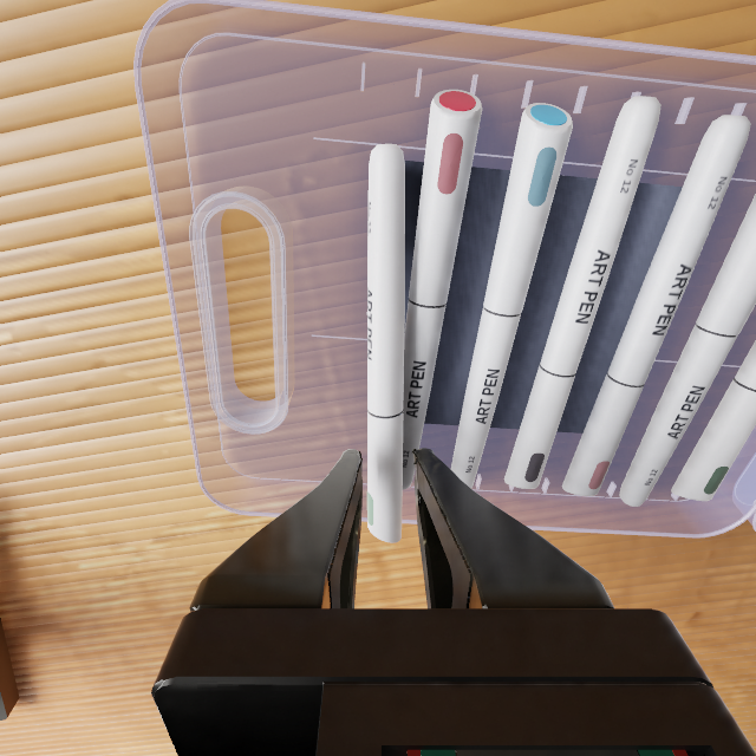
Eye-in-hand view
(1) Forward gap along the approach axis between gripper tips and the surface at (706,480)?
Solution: about 18 millimeters
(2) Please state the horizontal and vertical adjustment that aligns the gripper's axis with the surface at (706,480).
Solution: right 122 millimeters / down 22 millimeters
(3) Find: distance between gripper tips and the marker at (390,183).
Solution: about 82 millimeters
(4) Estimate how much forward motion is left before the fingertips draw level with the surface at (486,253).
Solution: about 26 millimeters
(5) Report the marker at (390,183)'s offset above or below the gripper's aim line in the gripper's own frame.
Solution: up 81 millimeters
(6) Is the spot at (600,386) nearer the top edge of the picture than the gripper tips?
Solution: yes
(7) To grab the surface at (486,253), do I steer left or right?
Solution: right
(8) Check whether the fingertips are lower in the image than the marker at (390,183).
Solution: yes
